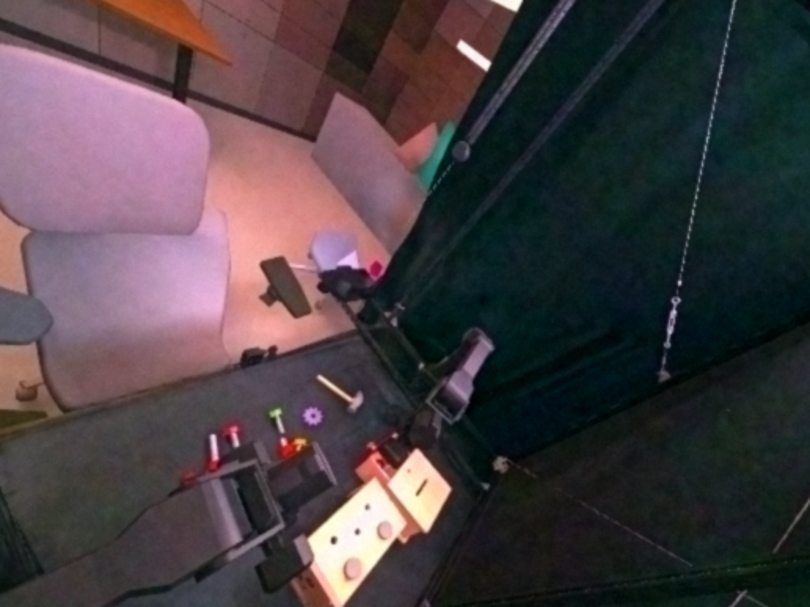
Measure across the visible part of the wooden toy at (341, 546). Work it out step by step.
Actual size ≈ 13.1 cm
Endpoints: (318, 528), (370, 569)
Size in the image = sqrt((370 - 318)^2 + (569 - 528)^2) = 66 px
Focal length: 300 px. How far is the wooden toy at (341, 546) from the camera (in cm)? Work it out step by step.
Depth = focal length * actual size / size in the image = 300 * 13.1 / 66 = 59.5 cm
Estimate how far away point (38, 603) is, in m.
0.188
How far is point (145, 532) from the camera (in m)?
0.227
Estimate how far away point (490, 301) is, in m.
1.110
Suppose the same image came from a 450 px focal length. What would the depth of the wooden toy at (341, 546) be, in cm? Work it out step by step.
Depth = focal length * actual size / size in the image = 450 * 13.1 / 66 = 89.3 cm
